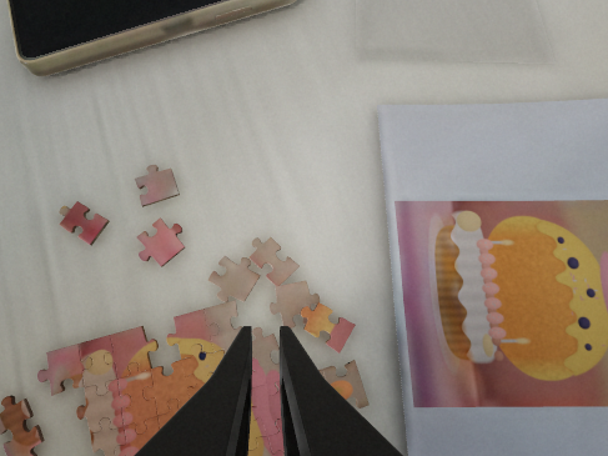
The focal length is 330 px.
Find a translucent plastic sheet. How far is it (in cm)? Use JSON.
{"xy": [445, 26], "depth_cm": 19.2}
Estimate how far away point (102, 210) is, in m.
0.174
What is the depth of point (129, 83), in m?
0.191
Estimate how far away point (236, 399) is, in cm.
6.7
